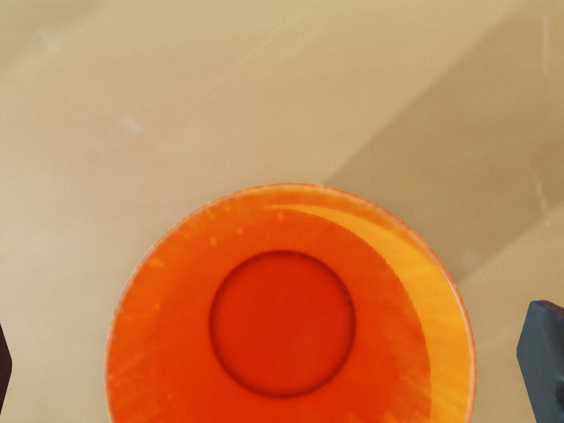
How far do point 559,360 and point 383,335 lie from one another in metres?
0.076

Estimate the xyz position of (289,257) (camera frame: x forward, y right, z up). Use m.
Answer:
(0.201, 0.003, -0.016)

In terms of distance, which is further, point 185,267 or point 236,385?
point 236,385

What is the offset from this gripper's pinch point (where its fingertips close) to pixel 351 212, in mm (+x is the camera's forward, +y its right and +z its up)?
(20, 18, 23)

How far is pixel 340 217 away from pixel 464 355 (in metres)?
0.041

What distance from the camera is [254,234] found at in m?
0.165

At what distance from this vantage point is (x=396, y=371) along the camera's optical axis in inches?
6.19

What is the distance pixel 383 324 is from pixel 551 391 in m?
0.072

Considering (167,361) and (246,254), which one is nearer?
(167,361)

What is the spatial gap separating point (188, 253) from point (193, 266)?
0.048 ft

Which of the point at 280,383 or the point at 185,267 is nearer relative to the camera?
the point at 185,267

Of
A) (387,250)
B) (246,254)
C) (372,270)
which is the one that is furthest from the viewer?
(246,254)

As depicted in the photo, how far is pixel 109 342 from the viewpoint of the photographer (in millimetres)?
117

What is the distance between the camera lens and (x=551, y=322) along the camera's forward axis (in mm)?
101

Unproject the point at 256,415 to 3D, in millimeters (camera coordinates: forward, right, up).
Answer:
(180, -8, -63)

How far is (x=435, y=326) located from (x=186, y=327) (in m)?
0.075

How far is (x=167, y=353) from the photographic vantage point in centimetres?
15.3

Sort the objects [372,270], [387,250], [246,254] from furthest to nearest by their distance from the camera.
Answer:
1. [246,254]
2. [372,270]
3. [387,250]

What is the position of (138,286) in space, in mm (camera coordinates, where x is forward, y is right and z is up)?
(123, -30, -16)

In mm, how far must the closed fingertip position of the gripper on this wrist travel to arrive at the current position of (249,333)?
90

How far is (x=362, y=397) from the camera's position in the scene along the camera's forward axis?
170mm

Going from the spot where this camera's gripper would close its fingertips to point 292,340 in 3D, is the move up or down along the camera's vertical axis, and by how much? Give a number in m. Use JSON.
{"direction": "down", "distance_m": 0.021}

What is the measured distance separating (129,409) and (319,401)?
8.0 centimetres

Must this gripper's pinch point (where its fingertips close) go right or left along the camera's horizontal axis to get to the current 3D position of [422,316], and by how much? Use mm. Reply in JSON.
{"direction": "right", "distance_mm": 37}

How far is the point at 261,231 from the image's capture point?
0.537ft

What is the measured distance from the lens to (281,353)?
19.8cm

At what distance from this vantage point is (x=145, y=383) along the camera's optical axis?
0.442ft
